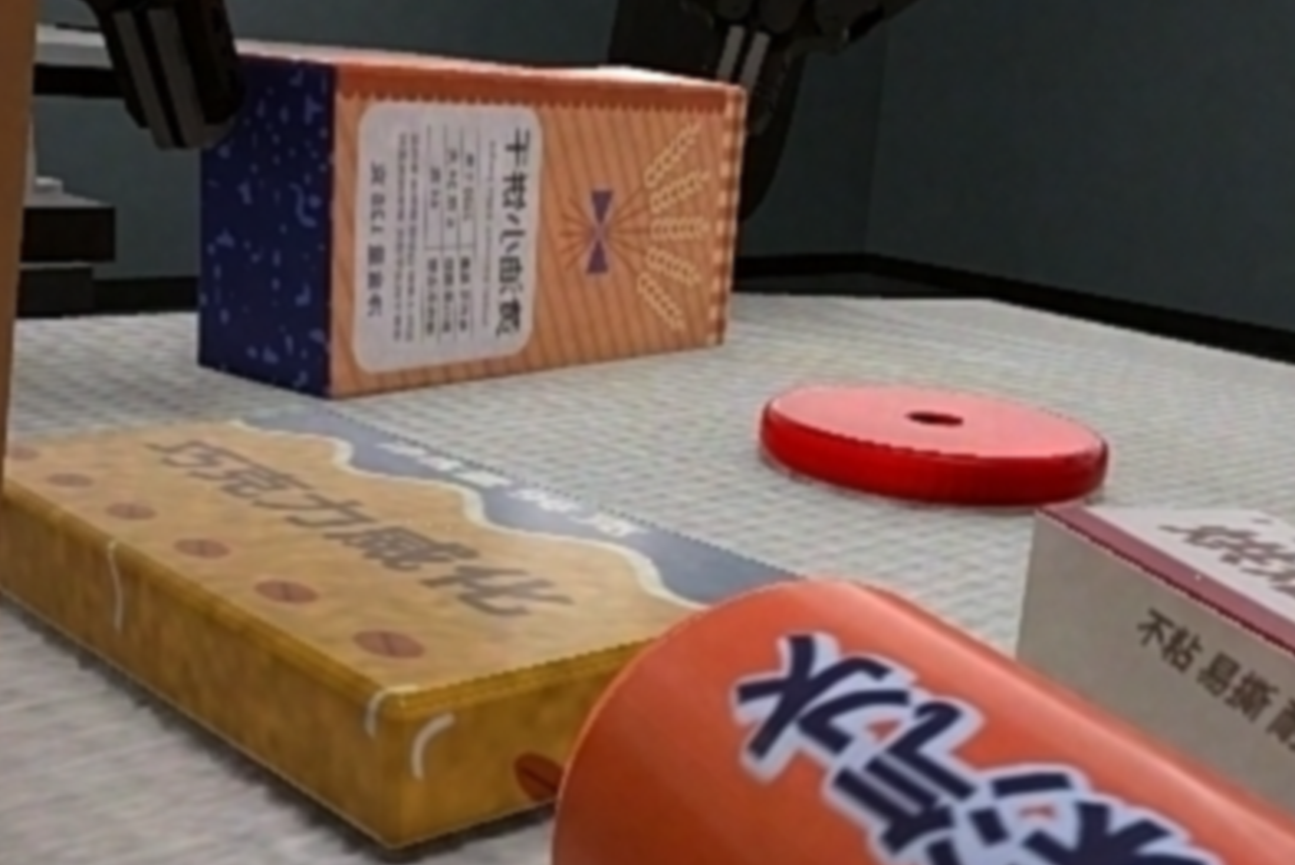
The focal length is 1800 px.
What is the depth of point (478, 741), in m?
0.243
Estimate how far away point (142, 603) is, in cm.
27.9
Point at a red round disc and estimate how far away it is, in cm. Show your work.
Position in the image: (803, 432)
Opposite edges: (759, 425), (1107, 468)
Size in pixels = √((1107 − 759)² + (468 − 425)²) = 351 px
Real size ≈ 9.2 cm
Distance = focal length × real size ÷ size in pixels = 1800 × 9.2 ÷ 351 = 47.2 cm
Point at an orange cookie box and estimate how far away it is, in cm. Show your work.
Position in the image: (333, 175)
Opposite edges: (460, 384), (476, 65)
Size in pixels = √((476 − 460)² + (384 − 65)²) = 319 px
Real size ≈ 9.2 cm
Distance = focal length × real size ÷ size in pixels = 1800 × 9.2 ÷ 319 = 51.9 cm
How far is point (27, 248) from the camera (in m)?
0.698
